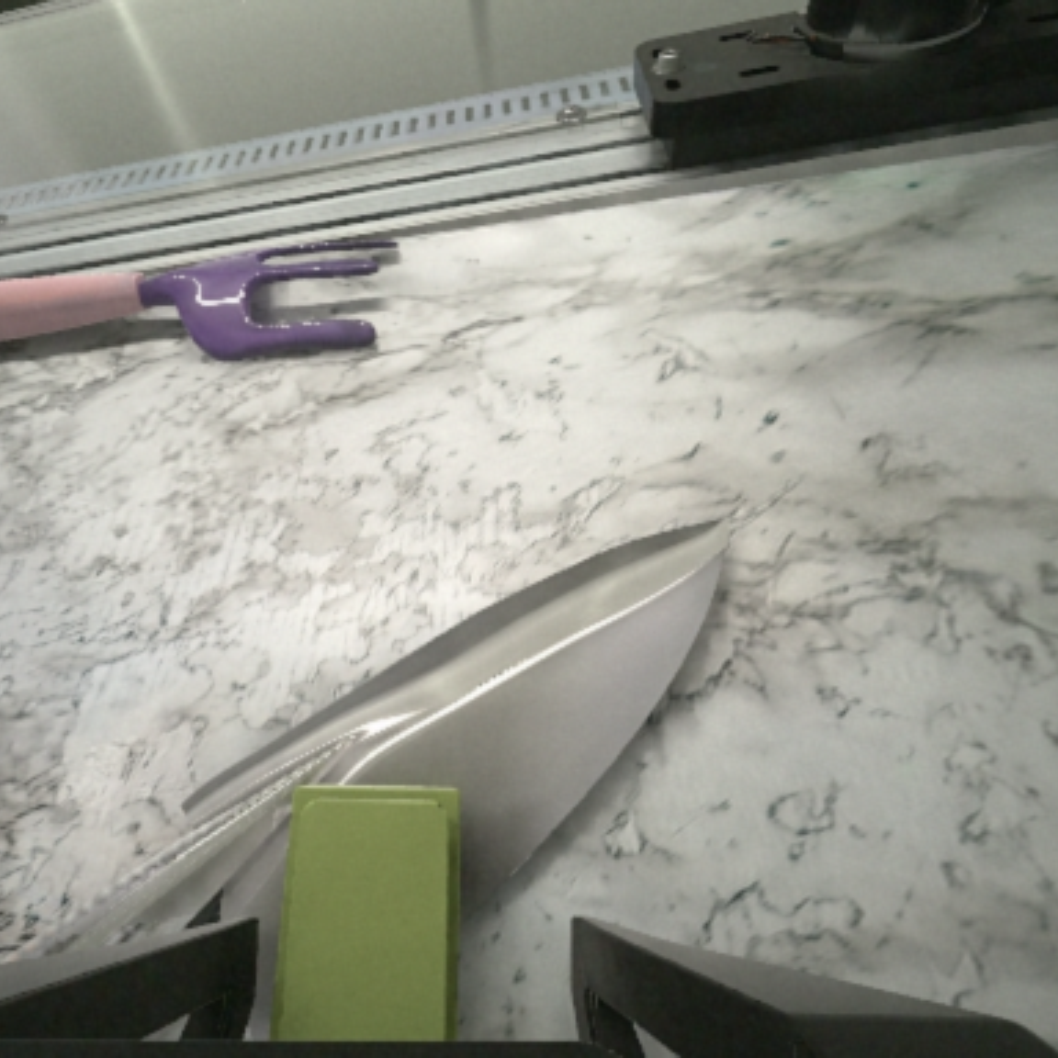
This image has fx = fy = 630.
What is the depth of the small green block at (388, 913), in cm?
11.3
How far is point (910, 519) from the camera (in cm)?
17.1
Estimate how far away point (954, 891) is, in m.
0.124
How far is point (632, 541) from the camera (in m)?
0.180
